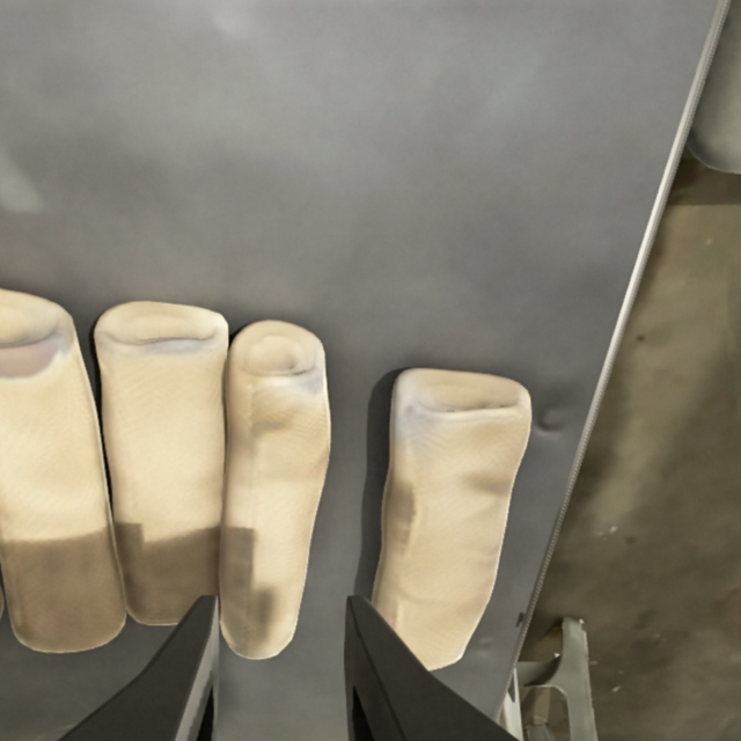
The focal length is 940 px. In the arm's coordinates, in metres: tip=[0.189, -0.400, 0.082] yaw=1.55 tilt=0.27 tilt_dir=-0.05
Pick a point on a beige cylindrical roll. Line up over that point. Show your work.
Beige cylindrical roll: pixel (461, 519)
Going straight down, the gripper lands at: (281, 424)
Gap right in the image: about 0.042 m
Gap up in the image: about -0.032 m
Image right, in the arm's axes = (cos(yaw), sin(yaw)) = (cos(1.55), sin(1.55)) = (0.021, 1.000)
Image up, in the arm's axes = (-sin(yaw), cos(yaw)) = (-1.000, 0.021)
Move = gap right * image right + gap up * image up = 0.042 * (0.021, 1.000) + (-0.032) * (-1.000, 0.021) = (0.033, 0.041) m
New position = tip + move = (0.189, -0.400) + (0.033, 0.041) = (0.222, -0.359) m
Length of the move = sqrt(0.033^2 + 0.041^2) = 0.053 m
Lined up to begin with (within 0.02 m)? 0.053 >= 0.02, so no
